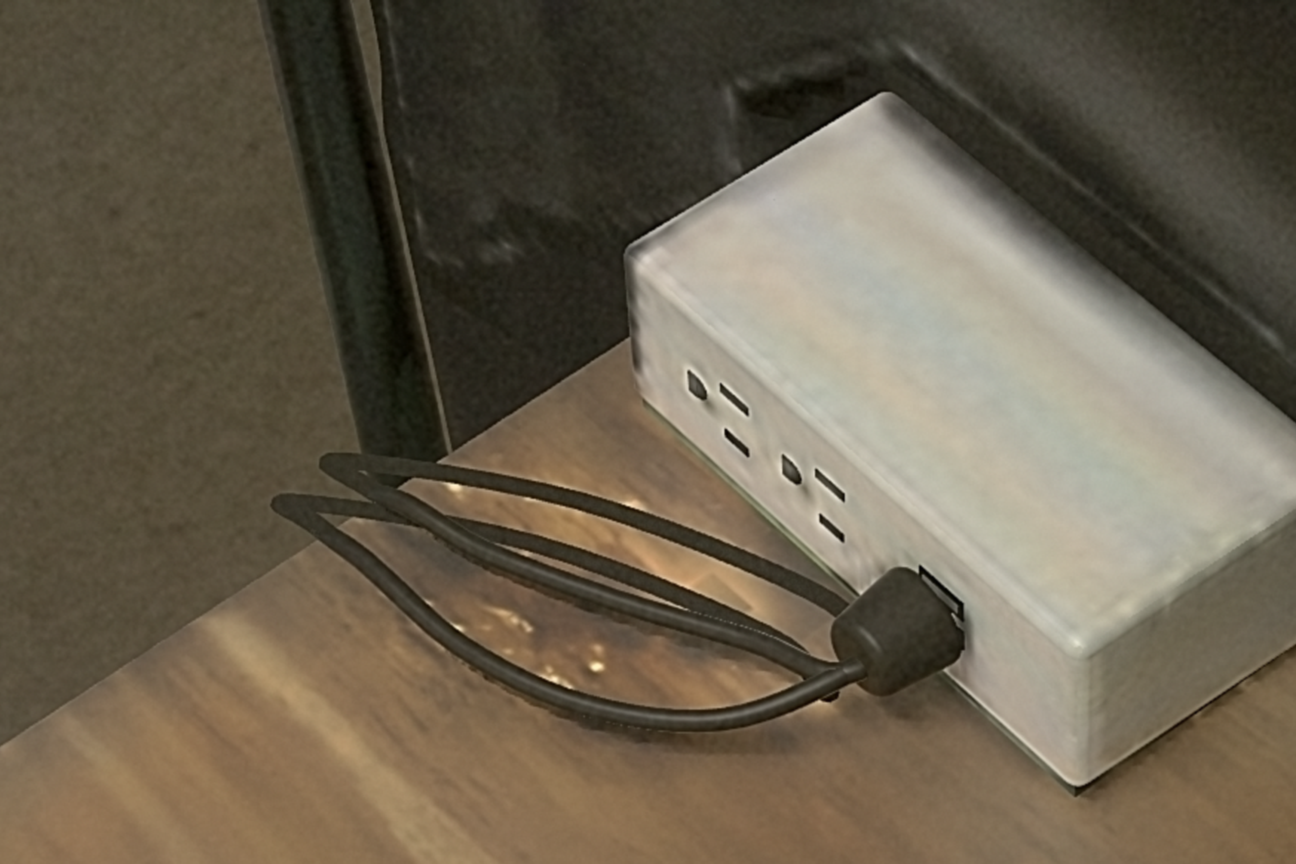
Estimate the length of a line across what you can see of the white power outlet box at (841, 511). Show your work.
Actual size: about 12.9 cm
Edges: (661, 731), (1068, 236)
Size in pixels = sqrt((1068 - 661)^2 + (731 - 236)^2) = 641 px
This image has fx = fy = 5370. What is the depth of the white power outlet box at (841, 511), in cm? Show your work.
Distance = focal length * actual size / size in pixels = 5370 * 12.9 / 641 = 108.1 cm
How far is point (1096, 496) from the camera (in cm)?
102.3
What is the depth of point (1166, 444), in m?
1.03
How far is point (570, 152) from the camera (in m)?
1.22
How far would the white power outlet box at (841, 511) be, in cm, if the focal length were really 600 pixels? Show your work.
Distance = focal length * actual size / size in pixels = 600 * 12.9 / 641 = 12.1 cm
